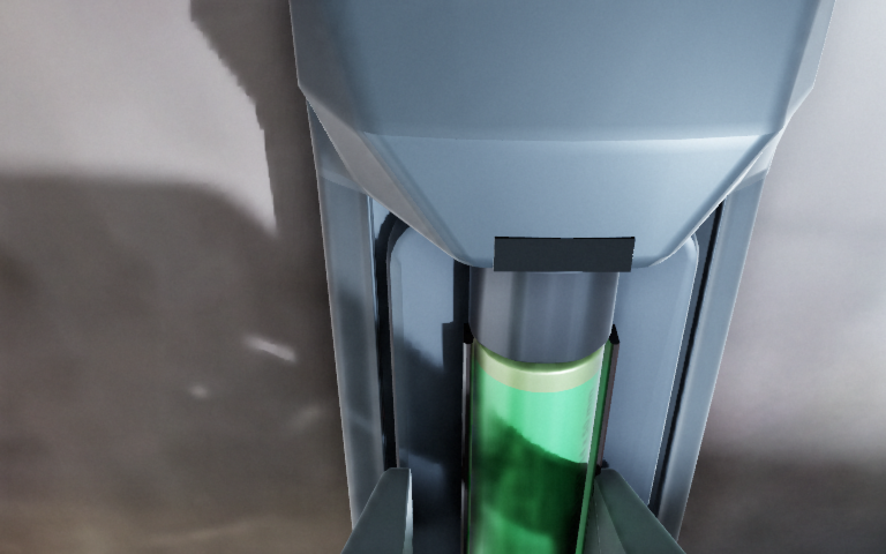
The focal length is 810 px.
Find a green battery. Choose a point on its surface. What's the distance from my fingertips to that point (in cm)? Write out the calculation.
Where the fingertips would meet: at (498, 500), depth ≈ 10.5 cm
Green battery: at (558, 412), depth ≈ 8.6 cm
Forward = object depth - fingertip depth = 8.6 - 10.5 = -1.9 cm
Right of the fingertips ≈ 0.5 cm
Down from the fingertips ≈ -1.5 cm
Straight-line distance = √(forward² + right² + down²) = √((-1.9)² + 0.5² + (-1.5)²) = 2.5 cm
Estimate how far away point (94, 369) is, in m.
0.117
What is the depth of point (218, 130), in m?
0.096
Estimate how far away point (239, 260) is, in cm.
10.6
